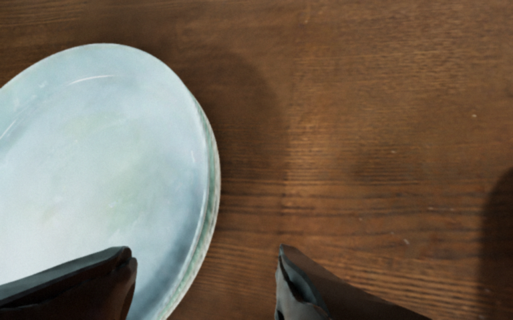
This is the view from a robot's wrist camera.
Question: vertical offset of pixel (x=508, y=43) from the tool axis in the tool frame? Tell me briefly.
Answer: Go 7.3cm up.

Question: What left-right shift would put the TCP in line with pixel (x=1, y=185)? Tell me briefly.
Answer: Just about 15.6cm left.

Question: With 4.5cm more along my pointing direction, would I still be short of pixel (x=1, y=185)?
Answer: yes

Question: need to line the fingers up with pixel (x=508, y=43), which way, left or right? Tell me briefly.
Answer: Pixel (x=508, y=43)? right.

